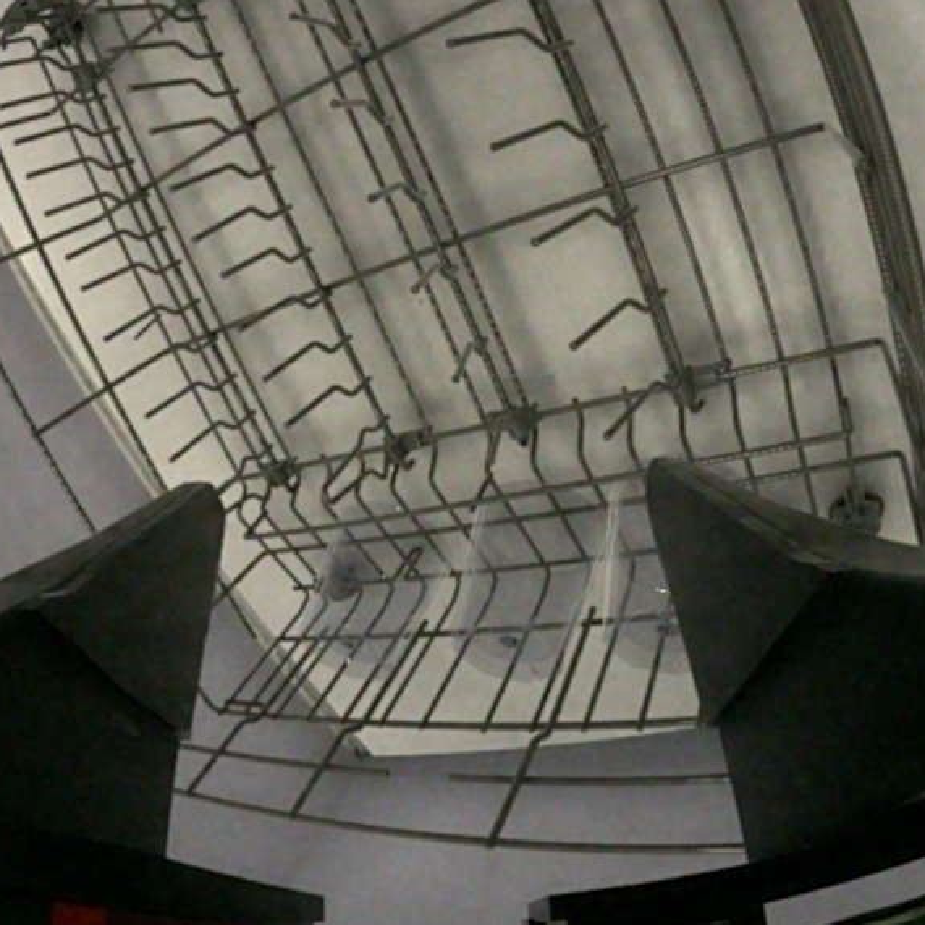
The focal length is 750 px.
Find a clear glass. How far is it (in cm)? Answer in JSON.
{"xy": [371, 641], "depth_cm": 41.7}
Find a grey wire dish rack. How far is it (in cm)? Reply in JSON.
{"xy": [836, 47], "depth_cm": 18.1}
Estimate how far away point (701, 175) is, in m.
0.360
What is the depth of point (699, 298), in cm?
39.1
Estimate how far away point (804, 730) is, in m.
0.087
